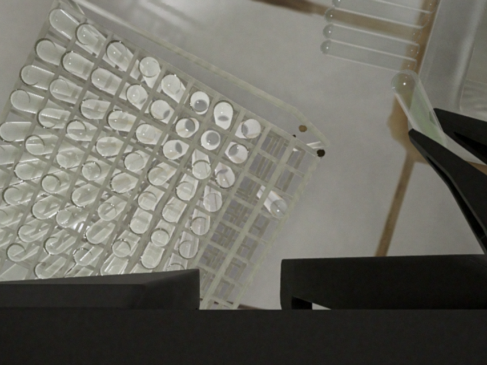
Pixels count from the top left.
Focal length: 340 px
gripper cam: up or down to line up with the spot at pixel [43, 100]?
As shown by the wrist cam, the gripper reaches the spot at pixel [43, 100] in aim by moving up.
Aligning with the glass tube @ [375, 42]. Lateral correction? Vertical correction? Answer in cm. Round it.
The gripper is lined up with the glass tube @ [375, 42] once it moves 11cm to the right and 11cm up.
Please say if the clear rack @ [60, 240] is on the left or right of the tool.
In this image, the clear rack @ [60, 240] sits on the gripper's left.
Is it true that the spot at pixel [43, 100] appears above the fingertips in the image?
Yes.
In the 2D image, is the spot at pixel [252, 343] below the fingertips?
Yes.
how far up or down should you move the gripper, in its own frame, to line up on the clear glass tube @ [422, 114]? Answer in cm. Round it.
The up/down offset of the clear glass tube @ [422, 114] from the tool axis, in the end effector's frame, is 6cm up.
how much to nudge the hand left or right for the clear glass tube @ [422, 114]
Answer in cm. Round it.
The left/right gap between the gripper fingers and the clear glass tube @ [422, 114] measures 9cm to the right.
